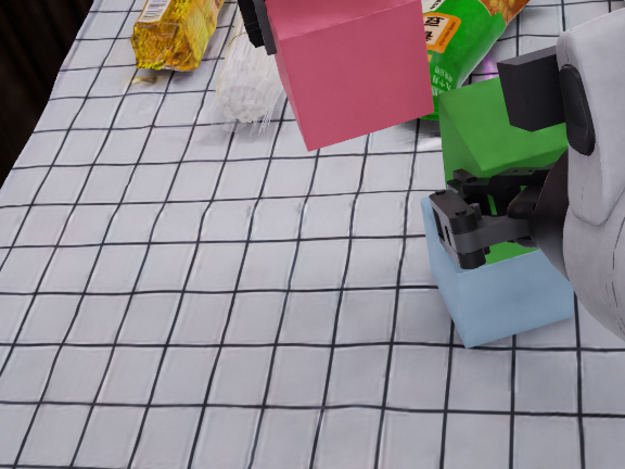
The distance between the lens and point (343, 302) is 657 mm.
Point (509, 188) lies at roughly 466 mm from the camera.
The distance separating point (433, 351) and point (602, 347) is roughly 102 mm.
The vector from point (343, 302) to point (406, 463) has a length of 131 mm.
